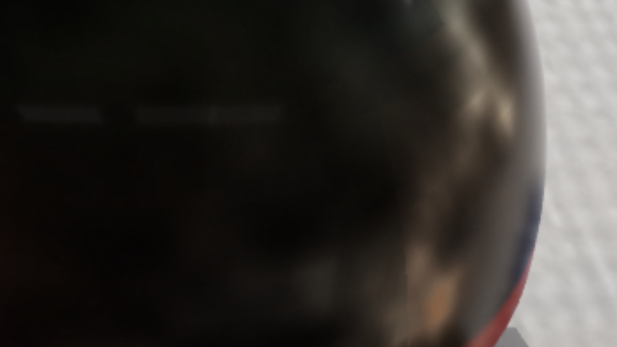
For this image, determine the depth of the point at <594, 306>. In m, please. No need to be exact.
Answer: The camera is 0.33 m from the point at <594, 306>.
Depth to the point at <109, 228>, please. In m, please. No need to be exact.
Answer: It's roughly 0.08 m from the lens.
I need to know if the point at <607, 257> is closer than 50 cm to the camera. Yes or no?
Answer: Yes.
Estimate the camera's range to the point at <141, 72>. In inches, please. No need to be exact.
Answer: Somewhere near 3 in.
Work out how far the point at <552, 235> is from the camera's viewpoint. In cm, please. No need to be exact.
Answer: Somewhere near 34 cm.
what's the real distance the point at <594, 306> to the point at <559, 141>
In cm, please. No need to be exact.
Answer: That's roughly 6 cm.
